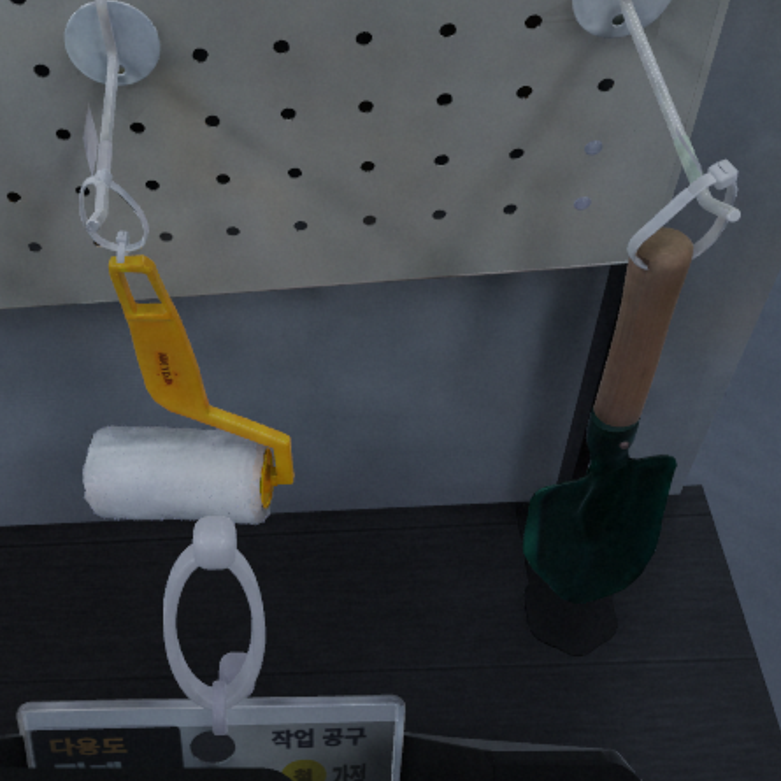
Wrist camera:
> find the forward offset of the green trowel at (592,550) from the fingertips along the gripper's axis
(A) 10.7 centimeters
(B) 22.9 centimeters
(B) 22.9 centimeters
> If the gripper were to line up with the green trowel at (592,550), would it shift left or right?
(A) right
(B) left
(A) right
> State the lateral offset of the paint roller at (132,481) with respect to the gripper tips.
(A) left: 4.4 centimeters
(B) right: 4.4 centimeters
(A) left: 4.4 centimeters
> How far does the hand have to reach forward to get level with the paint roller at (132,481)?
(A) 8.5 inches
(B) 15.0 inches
(A) 8.5 inches
